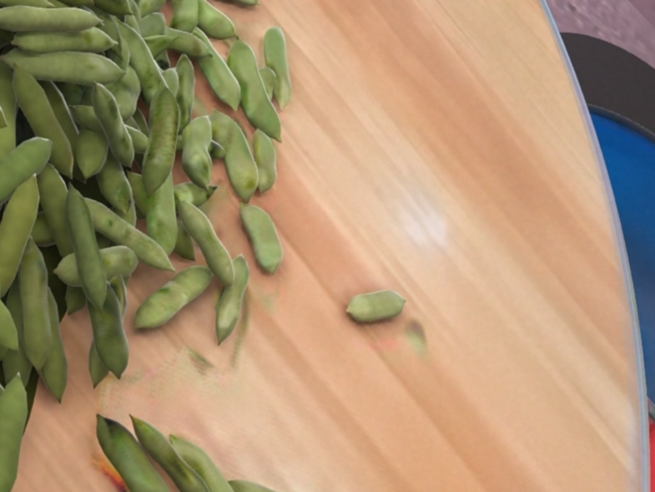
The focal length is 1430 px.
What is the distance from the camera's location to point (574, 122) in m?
0.77

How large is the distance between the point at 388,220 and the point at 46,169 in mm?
187

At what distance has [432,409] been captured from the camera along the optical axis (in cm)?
61.9

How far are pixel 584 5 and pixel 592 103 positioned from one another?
0.646 feet

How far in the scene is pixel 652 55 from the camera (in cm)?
219.0

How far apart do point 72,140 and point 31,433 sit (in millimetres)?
113

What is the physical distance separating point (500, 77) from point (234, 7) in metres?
0.16

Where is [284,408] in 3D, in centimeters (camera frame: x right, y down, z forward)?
(-1.7, 6.5, 57.9)

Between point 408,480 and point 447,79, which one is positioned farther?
point 447,79

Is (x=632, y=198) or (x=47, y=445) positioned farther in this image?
(x=632, y=198)

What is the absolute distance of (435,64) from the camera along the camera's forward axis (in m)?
0.73

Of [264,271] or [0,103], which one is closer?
[0,103]

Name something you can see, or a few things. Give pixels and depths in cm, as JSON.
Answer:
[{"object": "pod", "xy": [260, 230], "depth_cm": 60.8}]

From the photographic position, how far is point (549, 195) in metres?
0.73

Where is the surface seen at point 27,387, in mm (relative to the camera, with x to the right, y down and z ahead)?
(-109, 51, 524)

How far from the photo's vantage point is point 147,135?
23.31 inches

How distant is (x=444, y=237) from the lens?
67.5 cm

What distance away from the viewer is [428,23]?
74.7 cm
